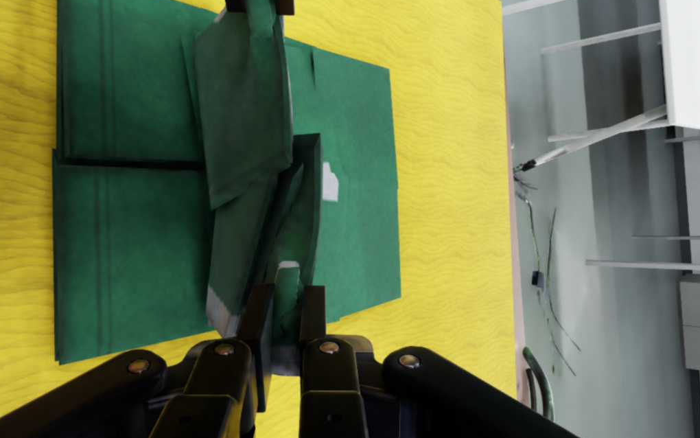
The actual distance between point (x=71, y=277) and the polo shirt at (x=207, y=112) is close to 8.8 centimetres.
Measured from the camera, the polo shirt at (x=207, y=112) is 21.4 centimetres away.
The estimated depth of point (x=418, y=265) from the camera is 38.7 centimetres.
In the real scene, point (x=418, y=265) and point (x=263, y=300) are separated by 25.4 centimetres, point to point.
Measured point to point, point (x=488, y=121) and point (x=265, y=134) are 34.8 centimetres apart.
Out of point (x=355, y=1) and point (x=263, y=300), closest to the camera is point (x=263, y=300).
